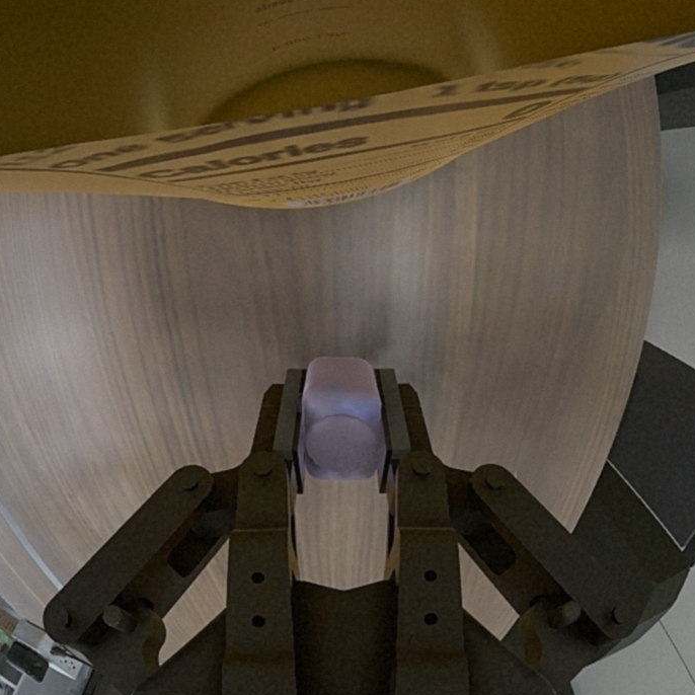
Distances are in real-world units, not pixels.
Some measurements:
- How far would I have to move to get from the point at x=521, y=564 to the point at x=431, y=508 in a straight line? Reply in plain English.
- Best guess: 1.1 inches.
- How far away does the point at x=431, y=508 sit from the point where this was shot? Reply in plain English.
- 3.0 inches from the camera.
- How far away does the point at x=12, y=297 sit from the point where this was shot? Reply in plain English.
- The camera is 5.2 inches from the point at x=12, y=297.
